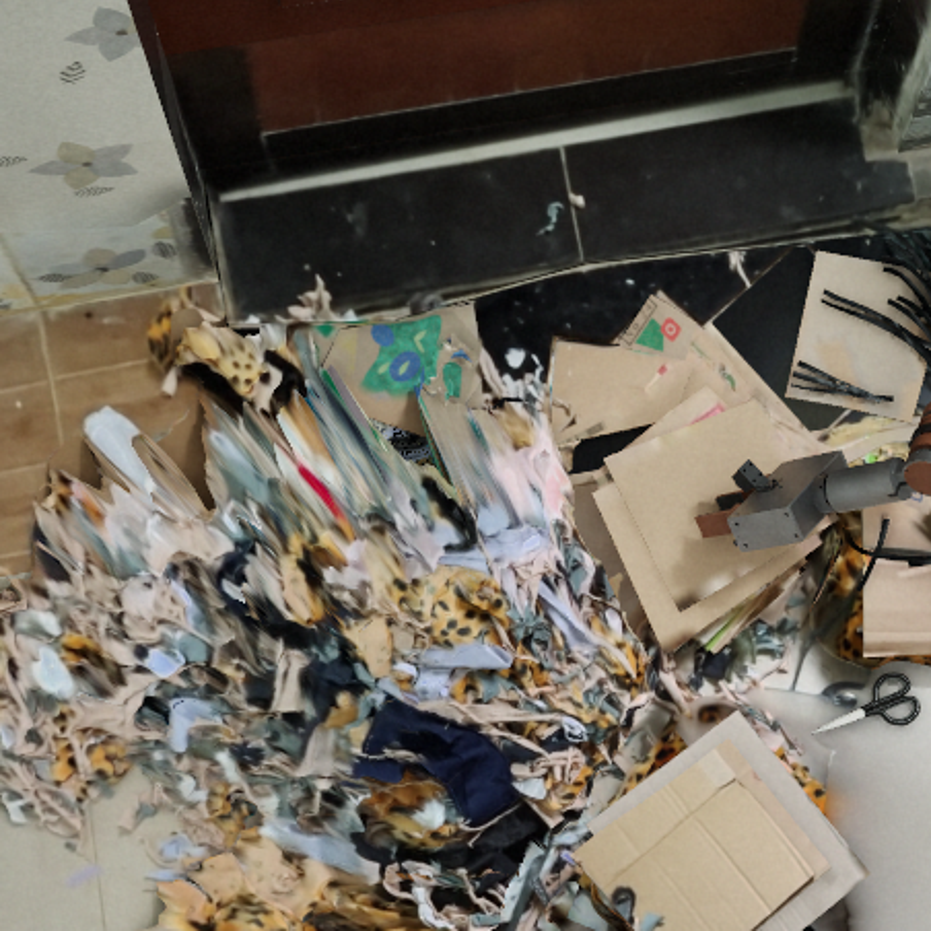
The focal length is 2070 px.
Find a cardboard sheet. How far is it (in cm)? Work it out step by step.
Pixel: (723, 868)
Edge pixels: (626, 922), (778, 800)
Apparent size = √((778 - 626)² + (922 - 800)²) = 195 px
Real size ≈ 22.0 cm
Distance from the camera = focal length × real size / apparent size = 2070 × 22.0 / 195 = 233.5 cm
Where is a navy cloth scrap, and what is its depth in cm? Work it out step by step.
Pixel: (487, 767)
Edge pixels: (371, 735), (518, 791)
Apparent size = √((518 - 371)² + (791 - 735)²) = 157 px
Real size ≈ 17.4 cm
Distance from the camera = focal length × real size / apparent size = 2070 × 17.4 / 157 = 229.4 cm
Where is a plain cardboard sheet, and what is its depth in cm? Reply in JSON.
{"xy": [796, 913], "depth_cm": 229.2}
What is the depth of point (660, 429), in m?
2.453
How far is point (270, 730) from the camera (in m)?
2.330
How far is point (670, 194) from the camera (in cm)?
261.8
